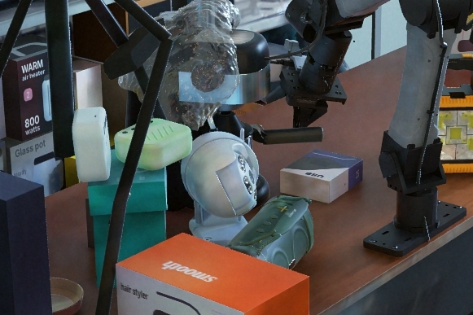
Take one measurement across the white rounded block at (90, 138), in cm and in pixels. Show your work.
Real size ≈ 10.2 cm
Endpoints: (87, 108), (96, 181)
Size in pixels = √((96 - 87)² + (181 - 108)²) = 74 px
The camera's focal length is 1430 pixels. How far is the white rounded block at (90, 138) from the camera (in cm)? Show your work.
Depth = focal length · real size / size in pixels = 1430 · 10.2 / 74 = 197.1 cm
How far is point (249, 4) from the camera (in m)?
4.201
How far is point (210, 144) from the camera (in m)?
2.058
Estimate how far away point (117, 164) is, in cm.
199.5
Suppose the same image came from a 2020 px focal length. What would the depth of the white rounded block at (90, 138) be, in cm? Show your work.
Depth = focal length · real size / size in pixels = 2020 · 10.2 / 74 = 278.4 cm
